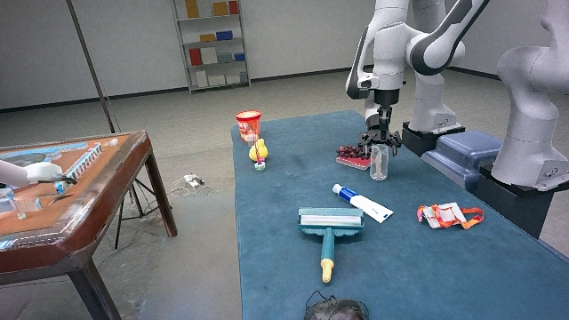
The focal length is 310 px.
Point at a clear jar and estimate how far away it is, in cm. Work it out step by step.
Position in the image: (380, 172)
Opposite edges: (378, 180), (380, 144)
Size in pixels = sqrt((380 - 378)^2 + (180 - 144)^2) = 36 px
Physical size: about 12.4 cm
Depth = focal length * physical size / size in pixels = 310 * 12.4 / 36 = 106.8 cm
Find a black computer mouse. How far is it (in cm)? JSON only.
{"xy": [328, 310], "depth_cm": 57.5}
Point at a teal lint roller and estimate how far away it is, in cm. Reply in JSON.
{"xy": [331, 224], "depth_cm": 81.2}
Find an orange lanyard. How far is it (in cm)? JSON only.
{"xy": [433, 214], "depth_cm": 83.0}
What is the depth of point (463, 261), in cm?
70.4
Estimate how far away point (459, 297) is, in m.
0.621
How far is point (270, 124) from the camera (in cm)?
171.3
